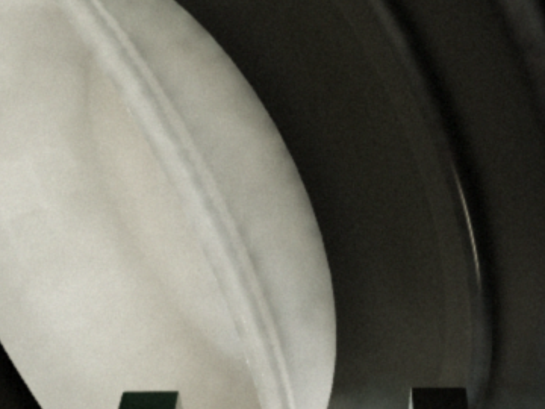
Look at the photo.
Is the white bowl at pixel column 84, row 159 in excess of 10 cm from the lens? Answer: Yes.
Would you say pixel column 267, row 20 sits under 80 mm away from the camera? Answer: No.
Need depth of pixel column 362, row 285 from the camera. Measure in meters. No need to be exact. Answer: 0.15 m.
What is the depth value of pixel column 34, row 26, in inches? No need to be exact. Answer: 7 in.
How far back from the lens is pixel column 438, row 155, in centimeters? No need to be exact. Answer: 12 cm.
